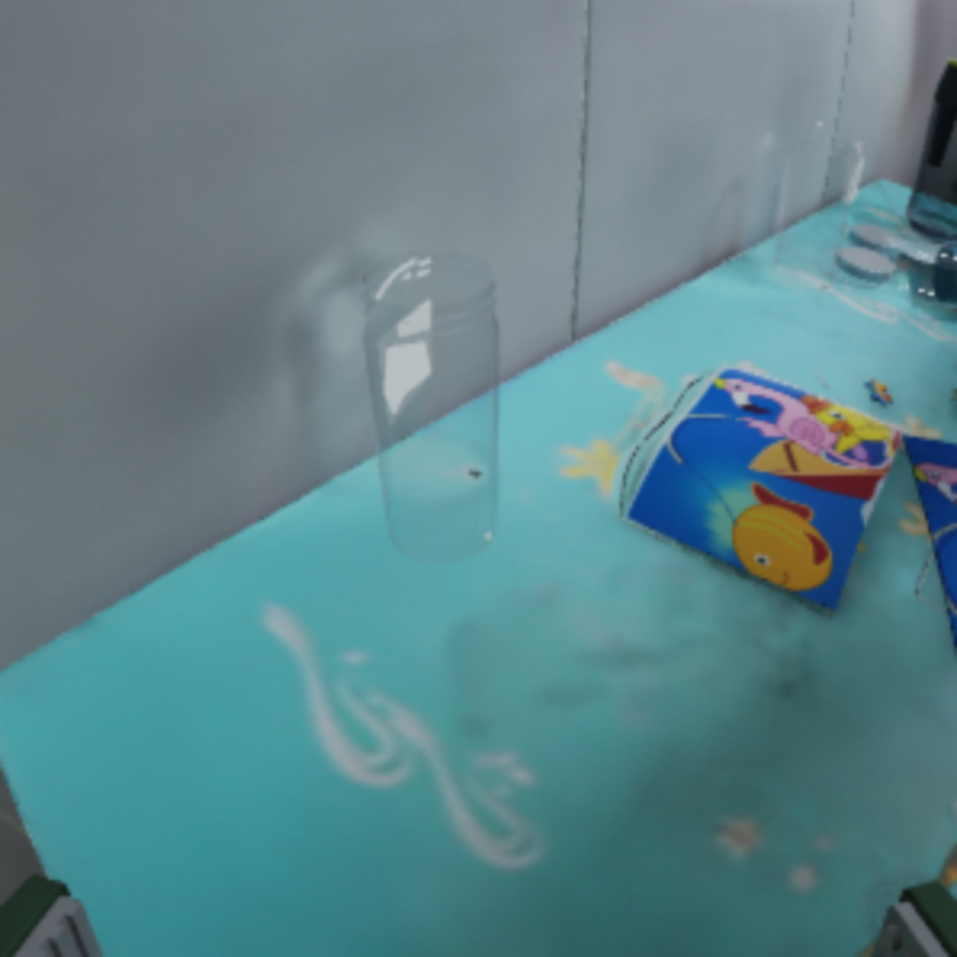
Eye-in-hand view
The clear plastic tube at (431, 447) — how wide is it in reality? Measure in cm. Roughly 4.5 centimeters.
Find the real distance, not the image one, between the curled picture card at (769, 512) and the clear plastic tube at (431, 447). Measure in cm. I'd say 15.0 centimeters.
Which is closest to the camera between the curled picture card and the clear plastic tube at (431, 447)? That's the clear plastic tube.
